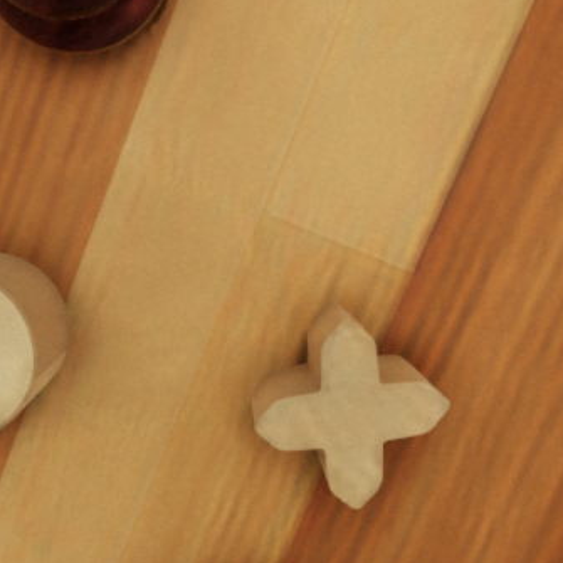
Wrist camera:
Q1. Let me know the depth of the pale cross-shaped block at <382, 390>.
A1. Approximately 144 millimeters

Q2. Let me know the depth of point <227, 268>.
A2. Approximately 165 millimeters

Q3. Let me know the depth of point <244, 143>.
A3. Approximately 162 millimeters

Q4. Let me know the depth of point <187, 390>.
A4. Approximately 167 millimeters

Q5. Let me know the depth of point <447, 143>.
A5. Approximately 165 millimeters

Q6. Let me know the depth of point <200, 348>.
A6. Approximately 166 millimeters

